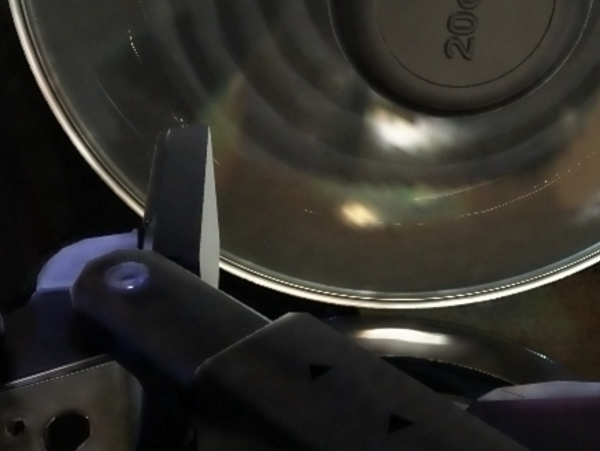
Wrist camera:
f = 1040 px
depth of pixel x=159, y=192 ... 5.2 inches
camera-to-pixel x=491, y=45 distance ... 8.1 inches
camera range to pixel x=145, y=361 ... 4.0 inches
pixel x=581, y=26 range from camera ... 8.2 inches
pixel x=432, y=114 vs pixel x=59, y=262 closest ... Pixel x=59, y=262
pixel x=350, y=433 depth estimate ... 3.3 inches
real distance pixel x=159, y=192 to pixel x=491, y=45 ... 3.9 inches
